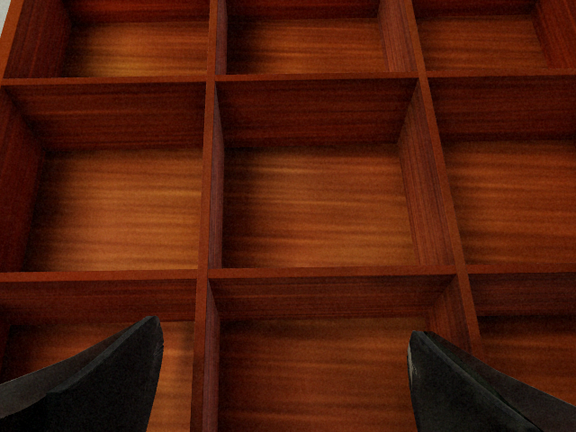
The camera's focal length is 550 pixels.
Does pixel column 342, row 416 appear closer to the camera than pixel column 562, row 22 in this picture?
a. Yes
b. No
a.
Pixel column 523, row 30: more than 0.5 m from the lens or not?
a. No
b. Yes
a.
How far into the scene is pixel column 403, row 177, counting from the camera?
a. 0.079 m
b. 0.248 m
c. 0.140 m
b.
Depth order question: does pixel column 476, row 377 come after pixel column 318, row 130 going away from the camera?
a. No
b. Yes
a.
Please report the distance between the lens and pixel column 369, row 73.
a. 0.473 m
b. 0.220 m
b.
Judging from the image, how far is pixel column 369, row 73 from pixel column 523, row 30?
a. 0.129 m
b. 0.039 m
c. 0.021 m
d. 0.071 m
a.
